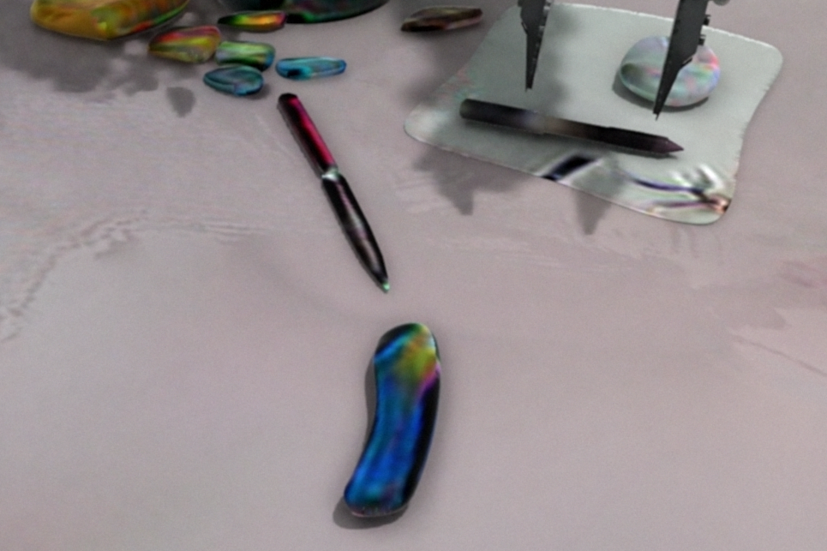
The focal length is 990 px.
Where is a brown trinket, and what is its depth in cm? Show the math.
Location: (414, 20)
Edge pixels: (403, 21), (482, 14)
Span in pixels = sqrt((482 - 403)^2 + (21 - 14)^2) = 79 px
Actual span: about 5.8 cm
Distance from the camera = focal length * actual span / span in pixels = 990 * 5.8 / 79 = 72.7 cm
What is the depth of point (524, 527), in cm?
39.3
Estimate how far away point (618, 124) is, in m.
0.625
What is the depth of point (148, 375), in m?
0.441
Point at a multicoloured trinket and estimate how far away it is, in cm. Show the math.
Location: (202, 43)
Edge pixels: (147, 44), (219, 44)
Span in pixels = 219 - 147 = 72 px
Actual span: about 4.9 cm
Distance from the camera = focal length * actual span / span in pixels = 990 * 4.9 / 72 = 67.4 cm
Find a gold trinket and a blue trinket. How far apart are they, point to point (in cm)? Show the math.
Gold trinket: at (91, 5), depth: about 68.6 cm
Blue trinket: at (404, 410), depth: about 41.7 cm
Gap in the image plane: about 35.3 cm
Depth gap = 68.6 - 41.7 = 26.9 cm
Total distance = sqrt(gap in the image plane^2 + depth gap^2) = sqrt(35.3^2 + 26.9^2) = 44.4 cm
